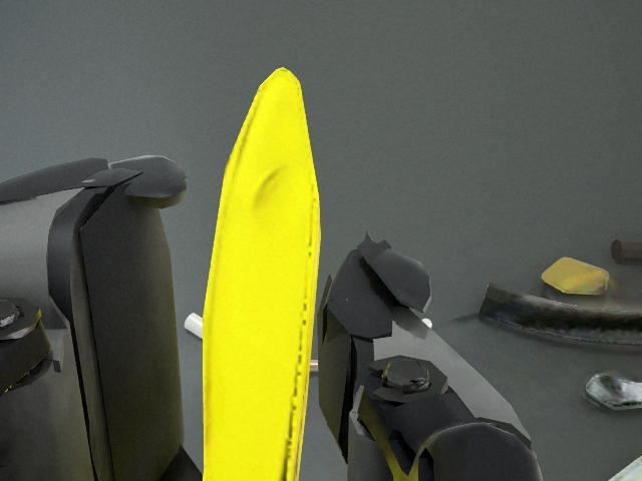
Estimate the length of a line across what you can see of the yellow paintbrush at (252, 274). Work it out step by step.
Actual size: about 1.8 cm
Edge pixels: (209, 271), (316, 280)
Apparent size = sqrt((316 - 209)^2 + (280 - 271)^2) = 107 px
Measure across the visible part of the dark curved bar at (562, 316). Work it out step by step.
Actual size: about 1.4 cm
Edge pixels: (558, 337), (565, 303)
Apparent size = sqrt((565 - 558)^2 + (337 - 303)^2) = 35 px
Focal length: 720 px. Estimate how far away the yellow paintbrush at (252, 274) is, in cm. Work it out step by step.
Distance = focal length * actual size / apparent size = 720 * 1.8 / 107 = 12.1 cm
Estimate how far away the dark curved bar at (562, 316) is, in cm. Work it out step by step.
Distance = focal length * actual size / apparent size = 720 * 1.4 / 35 = 28.8 cm
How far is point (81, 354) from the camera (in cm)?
8.5
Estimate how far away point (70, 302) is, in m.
0.081
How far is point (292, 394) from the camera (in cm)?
11.5
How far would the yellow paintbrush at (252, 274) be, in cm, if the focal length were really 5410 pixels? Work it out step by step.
Distance = focal length * actual size / apparent size = 5410 * 1.8 / 107 = 91.0 cm
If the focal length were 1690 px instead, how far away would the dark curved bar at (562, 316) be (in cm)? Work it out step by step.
Distance = focal length * actual size / apparent size = 1690 * 1.4 / 35 = 67.6 cm
